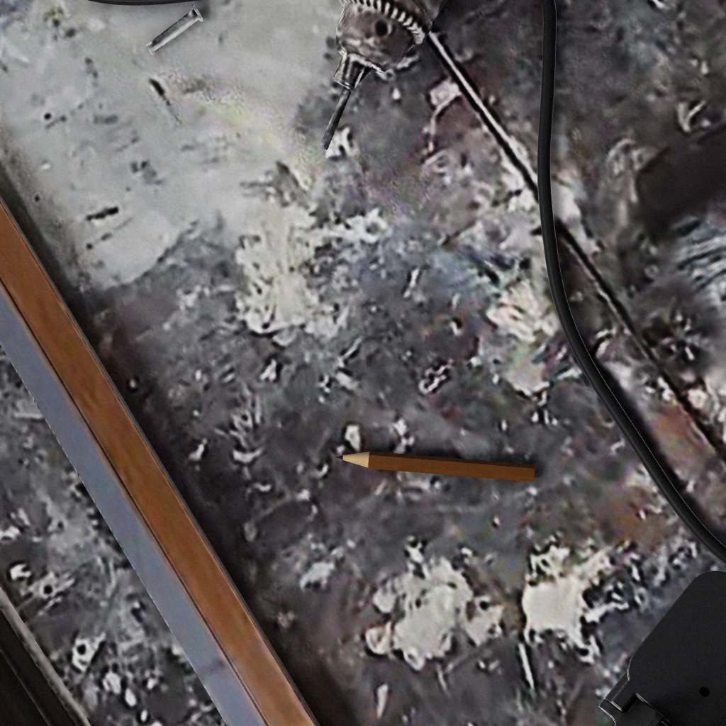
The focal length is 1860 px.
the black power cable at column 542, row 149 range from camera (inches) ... 31.4
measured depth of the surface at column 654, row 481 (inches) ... 30.7
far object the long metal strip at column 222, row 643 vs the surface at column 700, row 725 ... long metal strip at column 222, row 643
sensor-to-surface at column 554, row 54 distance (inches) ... 31.6
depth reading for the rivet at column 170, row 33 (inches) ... 31.9
